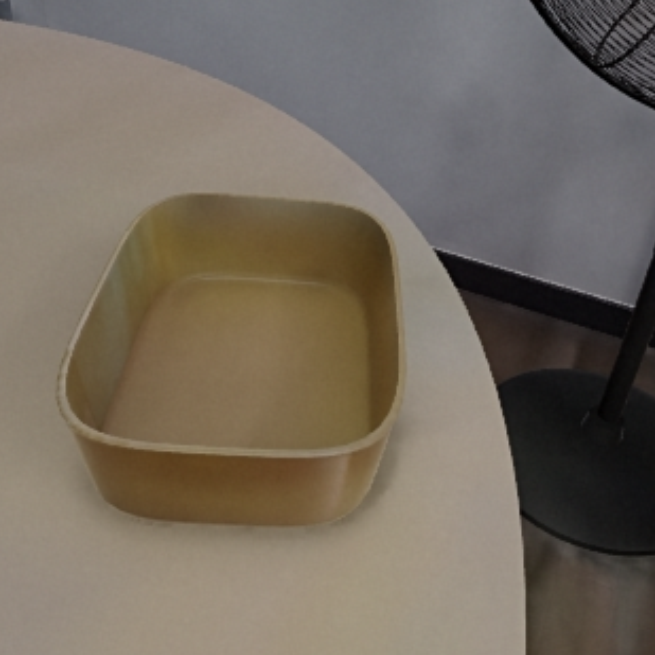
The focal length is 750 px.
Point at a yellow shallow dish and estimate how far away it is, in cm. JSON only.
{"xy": [276, 295], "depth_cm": 37.5}
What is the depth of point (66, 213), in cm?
42.6
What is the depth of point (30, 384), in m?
0.312
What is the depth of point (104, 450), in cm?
23.4
